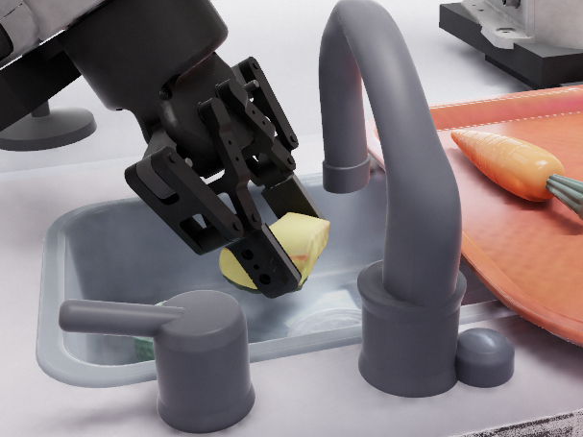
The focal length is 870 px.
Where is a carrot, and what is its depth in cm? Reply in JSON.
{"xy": [532, 167], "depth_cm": 47.4}
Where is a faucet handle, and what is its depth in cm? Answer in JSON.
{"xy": [222, 396], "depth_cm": 32.5}
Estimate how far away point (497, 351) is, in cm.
34.7
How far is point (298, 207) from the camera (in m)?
0.494
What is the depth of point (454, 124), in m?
0.605
